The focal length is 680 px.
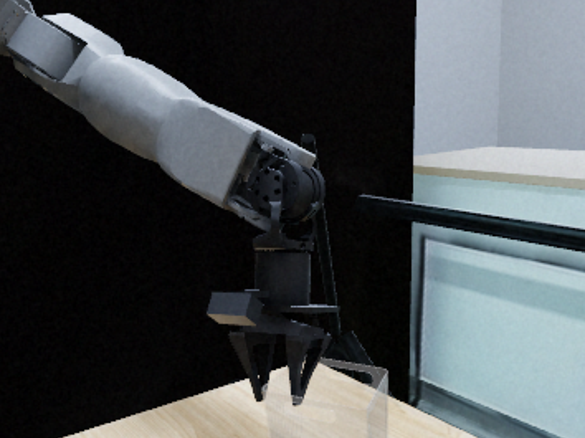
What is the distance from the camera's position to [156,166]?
2048mm

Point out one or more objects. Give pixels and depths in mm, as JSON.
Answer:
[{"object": "plastic box", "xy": [339, 425], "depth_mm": 619}]

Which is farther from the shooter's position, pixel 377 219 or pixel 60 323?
pixel 377 219

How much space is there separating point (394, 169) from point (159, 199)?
0.710 metres

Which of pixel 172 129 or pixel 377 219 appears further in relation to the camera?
pixel 377 219

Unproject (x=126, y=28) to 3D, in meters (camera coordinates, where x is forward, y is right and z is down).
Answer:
(1.911, -0.461, -0.524)

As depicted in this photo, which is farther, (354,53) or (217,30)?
(217,30)

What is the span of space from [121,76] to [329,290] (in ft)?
3.360

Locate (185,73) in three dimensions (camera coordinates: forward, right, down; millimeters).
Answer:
(2076, -323, -437)

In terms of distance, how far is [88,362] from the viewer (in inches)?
75.78

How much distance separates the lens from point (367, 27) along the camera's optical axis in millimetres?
1863

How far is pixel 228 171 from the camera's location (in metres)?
0.711

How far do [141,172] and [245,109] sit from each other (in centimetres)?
39.9

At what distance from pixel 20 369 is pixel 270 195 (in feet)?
4.638

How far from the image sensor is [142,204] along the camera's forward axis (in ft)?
6.569

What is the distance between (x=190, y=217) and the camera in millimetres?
2140

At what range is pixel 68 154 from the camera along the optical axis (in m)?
1.823

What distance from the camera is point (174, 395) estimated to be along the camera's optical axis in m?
2.170
